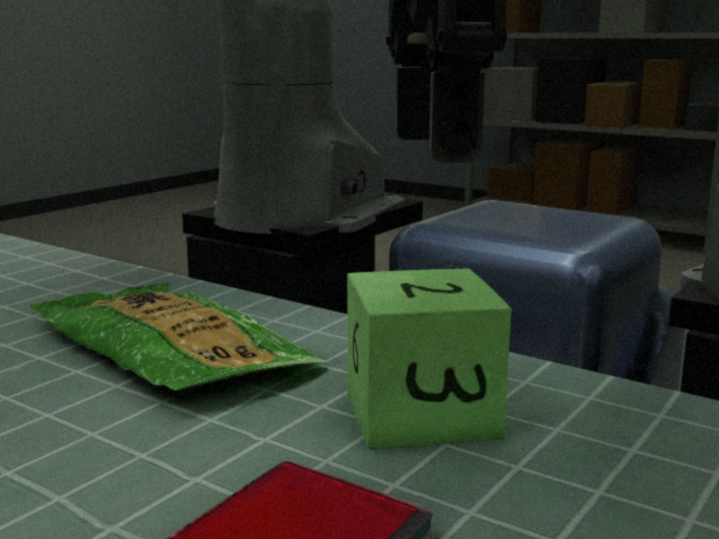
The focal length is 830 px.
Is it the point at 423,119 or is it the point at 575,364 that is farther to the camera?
the point at 575,364

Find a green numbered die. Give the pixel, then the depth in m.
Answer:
[411, 347], 0.397 m

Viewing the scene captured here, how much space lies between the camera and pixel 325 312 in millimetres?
611

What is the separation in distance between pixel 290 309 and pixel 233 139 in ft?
0.835

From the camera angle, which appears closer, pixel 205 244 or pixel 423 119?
pixel 423 119

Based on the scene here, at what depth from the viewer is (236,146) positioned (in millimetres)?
803

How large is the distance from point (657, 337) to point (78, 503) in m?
0.571

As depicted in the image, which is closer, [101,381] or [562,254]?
[101,381]

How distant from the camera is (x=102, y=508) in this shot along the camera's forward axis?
0.358m

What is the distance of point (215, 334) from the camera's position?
50.6cm

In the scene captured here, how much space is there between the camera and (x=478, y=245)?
0.714 metres

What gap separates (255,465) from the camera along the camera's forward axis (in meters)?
0.394

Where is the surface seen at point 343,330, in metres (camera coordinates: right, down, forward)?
(-0.011, 0.042, 0.576)

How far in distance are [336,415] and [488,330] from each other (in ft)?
0.331

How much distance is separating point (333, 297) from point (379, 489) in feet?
1.563

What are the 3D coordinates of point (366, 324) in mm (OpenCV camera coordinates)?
(3, 26, 397)

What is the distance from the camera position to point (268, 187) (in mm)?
795

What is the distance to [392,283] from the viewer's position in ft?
1.429
